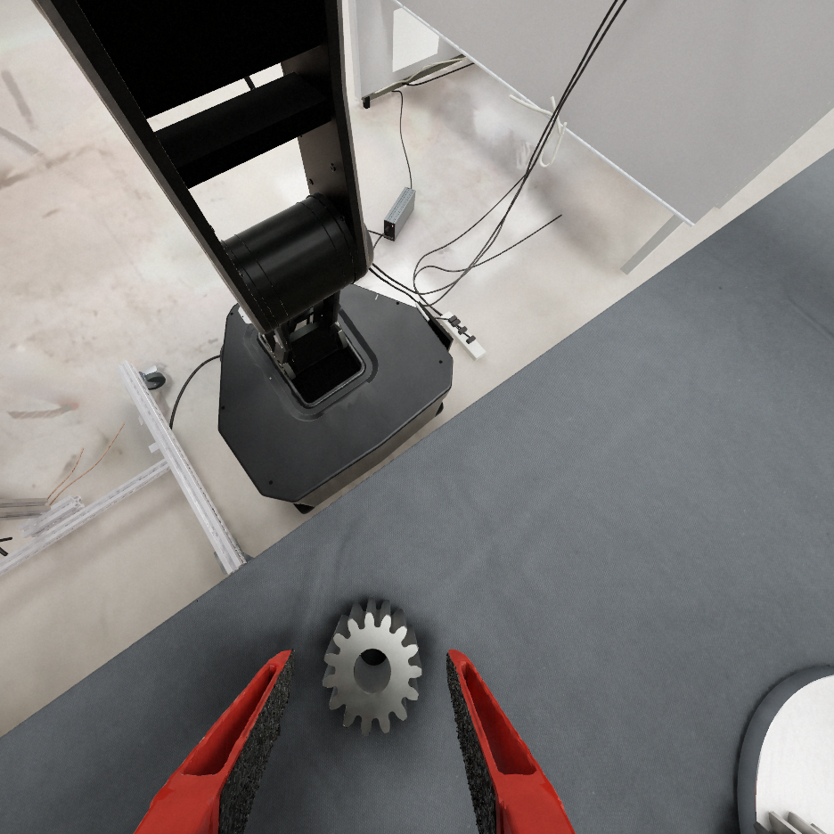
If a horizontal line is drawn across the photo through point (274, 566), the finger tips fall below it.
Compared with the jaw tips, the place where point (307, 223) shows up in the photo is higher.
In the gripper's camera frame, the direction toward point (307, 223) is up.
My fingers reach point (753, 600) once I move 19.7 cm right, 0.6 cm up and 3.4 cm forward.
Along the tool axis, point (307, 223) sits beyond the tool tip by 22.7 cm.
